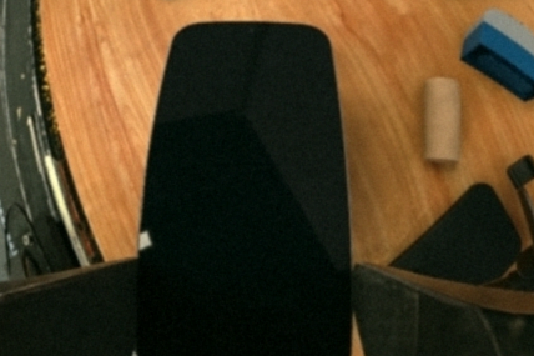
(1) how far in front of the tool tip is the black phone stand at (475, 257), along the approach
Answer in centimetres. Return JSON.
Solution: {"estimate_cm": 3.8}
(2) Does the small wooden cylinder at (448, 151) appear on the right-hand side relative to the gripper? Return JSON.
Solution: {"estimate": true}
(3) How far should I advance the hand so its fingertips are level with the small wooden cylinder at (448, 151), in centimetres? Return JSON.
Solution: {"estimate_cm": 6.8}
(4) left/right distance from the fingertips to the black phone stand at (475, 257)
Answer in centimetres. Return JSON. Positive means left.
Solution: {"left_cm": -14.9}
